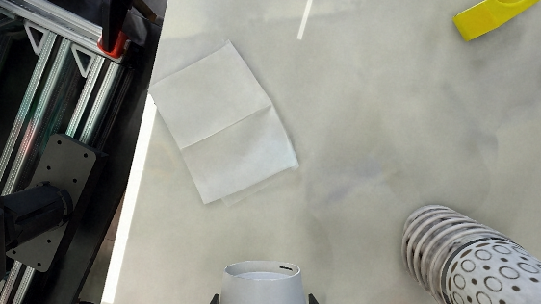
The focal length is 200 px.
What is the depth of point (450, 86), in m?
0.227
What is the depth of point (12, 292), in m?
0.323
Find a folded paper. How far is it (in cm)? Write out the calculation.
Position in the image: (208, 126)
Opposite edges: (193, 63), (257, 191)
Span in pixels = sqrt((257 - 193)**2 + (191 - 63)**2) = 143 px
Physical span ~ 16.5 cm
Distance from the camera = focal length * physical span / span in pixels = 200 * 16.5 / 143 = 23.1 cm
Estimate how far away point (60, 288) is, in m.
0.358
